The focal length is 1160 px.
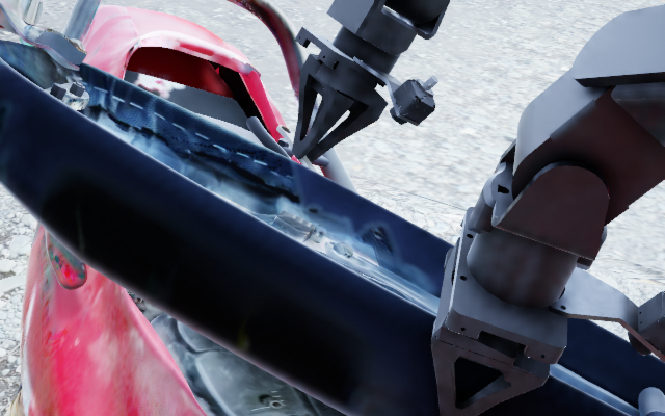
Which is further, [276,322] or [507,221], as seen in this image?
[276,322]

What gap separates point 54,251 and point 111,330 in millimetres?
79

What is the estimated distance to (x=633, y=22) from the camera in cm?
55.7

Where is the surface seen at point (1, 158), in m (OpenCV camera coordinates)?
(-0.211, -0.031, 0.739)

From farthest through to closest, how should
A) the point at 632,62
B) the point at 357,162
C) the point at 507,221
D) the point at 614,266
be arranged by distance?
the point at 357,162 > the point at 614,266 > the point at 507,221 > the point at 632,62

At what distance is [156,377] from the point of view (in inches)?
29.99

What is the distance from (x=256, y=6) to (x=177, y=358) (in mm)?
539

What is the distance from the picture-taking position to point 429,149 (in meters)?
2.894

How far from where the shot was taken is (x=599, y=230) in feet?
1.921

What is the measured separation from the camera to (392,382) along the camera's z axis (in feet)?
2.275

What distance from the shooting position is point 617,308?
0.651 m

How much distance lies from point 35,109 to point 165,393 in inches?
7.81

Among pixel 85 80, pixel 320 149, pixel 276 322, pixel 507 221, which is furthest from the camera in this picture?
pixel 320 149

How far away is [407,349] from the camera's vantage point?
68.8cm

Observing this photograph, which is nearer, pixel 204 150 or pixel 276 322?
pixel 276 322

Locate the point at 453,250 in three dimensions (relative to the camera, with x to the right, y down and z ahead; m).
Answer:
(0.071, 0.025, 0.679)

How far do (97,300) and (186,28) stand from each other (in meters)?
0.464

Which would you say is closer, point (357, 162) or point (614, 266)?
point (614, 266)

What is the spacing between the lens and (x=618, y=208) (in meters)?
0.586

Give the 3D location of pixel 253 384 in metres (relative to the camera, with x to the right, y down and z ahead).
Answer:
(-0.053, 0.118, 0.780)

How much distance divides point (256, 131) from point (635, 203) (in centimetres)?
176.1

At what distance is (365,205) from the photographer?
0.928m

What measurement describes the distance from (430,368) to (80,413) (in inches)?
10.58
